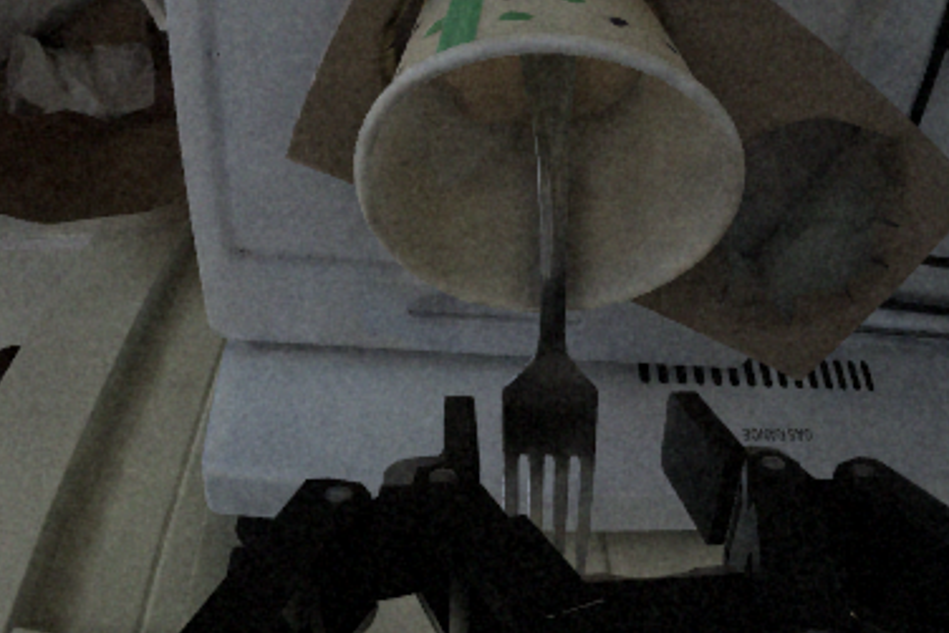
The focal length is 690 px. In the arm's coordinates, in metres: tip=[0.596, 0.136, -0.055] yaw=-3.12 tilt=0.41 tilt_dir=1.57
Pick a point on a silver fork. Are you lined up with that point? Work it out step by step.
Silver fork: at (551, 397)
Spot straight below the gripper: (559, 365)
Error right in the image ≈ -0.001 m
Error up in the image ≈ -0.009 m
Image right, in the arm's axes = (cos(yaw), sin(yaw)) = (cos(-3.12), sin(-3.12)) = (-1.000, -0.022)
Image up, in the arm's axes = (-sin(yaw), cos(yaw)) = (0.022, -1.000)
Move = error right × image right + error up × image up = -0.001 × (-1.000, -0.022) + (-0.009) × (0.022, -1.000) = (0.001, 0.009) m
Goal = tip + move = (0.596, 0.136) + (0.001, 0.009) = (0.597, 0.145) m
Length of the move = √(0.001² + 0.009²) = 0.009 m
Lined up (within 0.02 m)? 0.009 < 0.02, so yes
